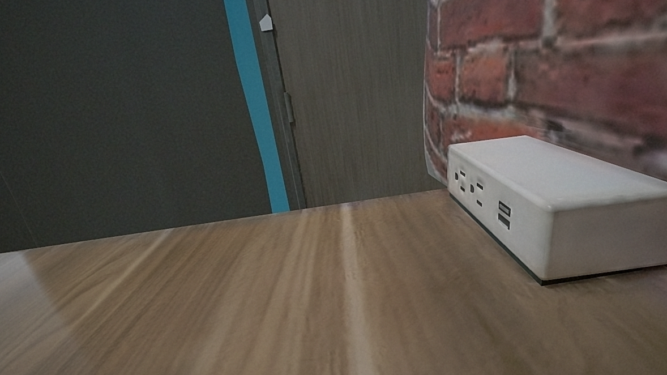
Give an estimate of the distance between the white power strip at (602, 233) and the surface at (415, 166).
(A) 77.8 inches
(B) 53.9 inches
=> (B)
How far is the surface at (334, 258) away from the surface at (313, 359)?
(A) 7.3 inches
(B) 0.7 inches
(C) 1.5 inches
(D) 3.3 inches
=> (D)
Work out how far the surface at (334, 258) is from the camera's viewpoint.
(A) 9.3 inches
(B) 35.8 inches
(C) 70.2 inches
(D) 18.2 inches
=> (A)
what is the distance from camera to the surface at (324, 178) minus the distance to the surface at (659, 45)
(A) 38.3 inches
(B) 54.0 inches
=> (B)
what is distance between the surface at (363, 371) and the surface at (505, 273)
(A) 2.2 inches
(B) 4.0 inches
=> (B)
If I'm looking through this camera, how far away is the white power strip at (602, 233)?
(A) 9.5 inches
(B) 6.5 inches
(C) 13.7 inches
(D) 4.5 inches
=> (B)
